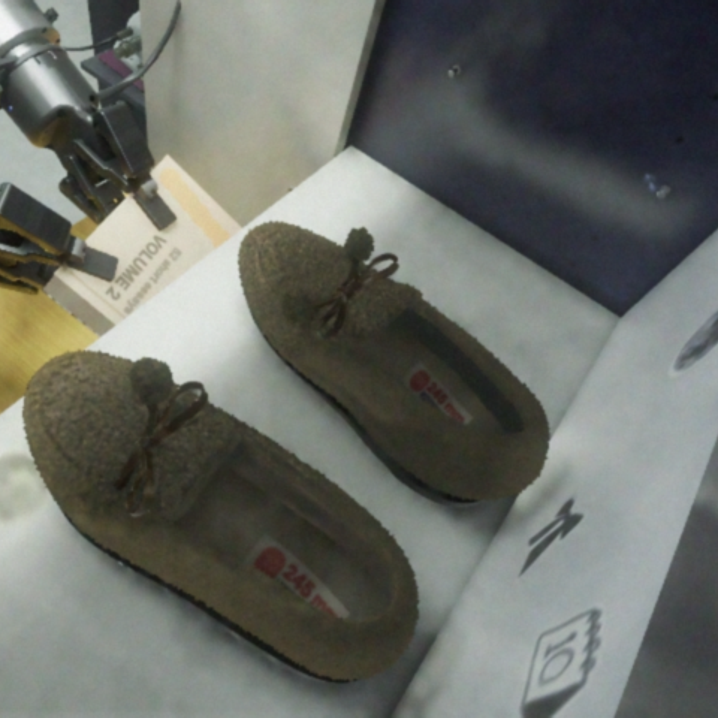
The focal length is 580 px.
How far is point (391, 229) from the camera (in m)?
0.51
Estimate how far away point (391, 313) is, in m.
0.35
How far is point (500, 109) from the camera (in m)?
0.45
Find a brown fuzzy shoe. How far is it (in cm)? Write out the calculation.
Position in the image: (252, 540)
Edge pixels: (31, 377), (403, 654)
Apparent size = sqrt((403 - 31)^2 + (654 - 377)^2) = 464 px
Physical size ≈ 24.1 cm
Distance from the camera = focal length * physical size / apparent size = 580 * 24.1 / 464 = 30.1 cm
